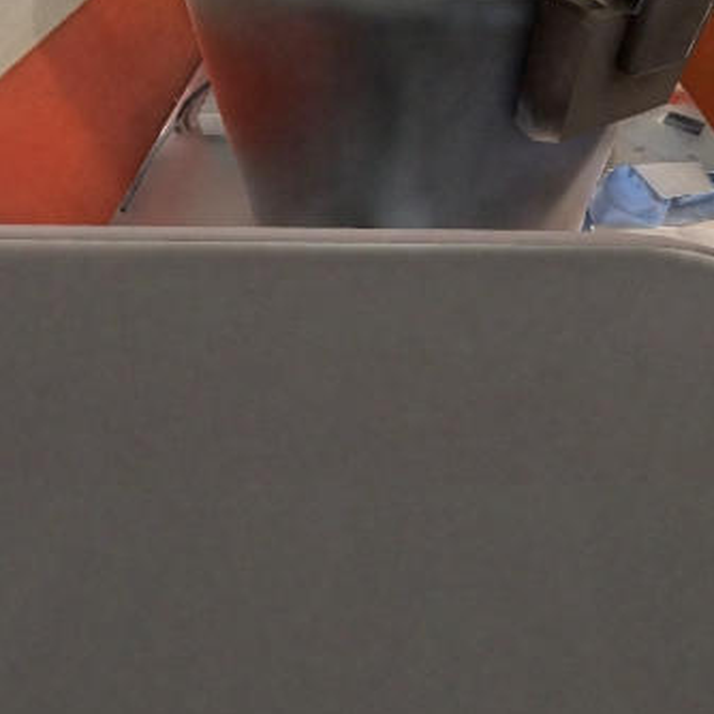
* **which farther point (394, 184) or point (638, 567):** point (394, 184)
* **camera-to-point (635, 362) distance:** 5 cm
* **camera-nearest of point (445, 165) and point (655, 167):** point (445, 165)
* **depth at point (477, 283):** 6 cm
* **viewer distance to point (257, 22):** 24 cm
